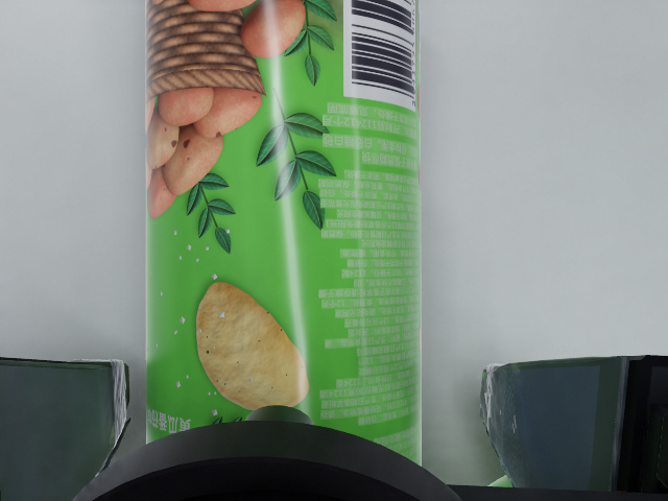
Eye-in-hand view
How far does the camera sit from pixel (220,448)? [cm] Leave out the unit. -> 8.1
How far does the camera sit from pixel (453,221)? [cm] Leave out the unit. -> 23.0
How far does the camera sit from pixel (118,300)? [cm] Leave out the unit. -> 21.8
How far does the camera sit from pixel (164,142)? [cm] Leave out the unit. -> 16.7
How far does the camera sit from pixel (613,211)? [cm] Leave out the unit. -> 23.6
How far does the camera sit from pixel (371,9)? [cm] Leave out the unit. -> 16.3
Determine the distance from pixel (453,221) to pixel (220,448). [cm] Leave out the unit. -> 15.9
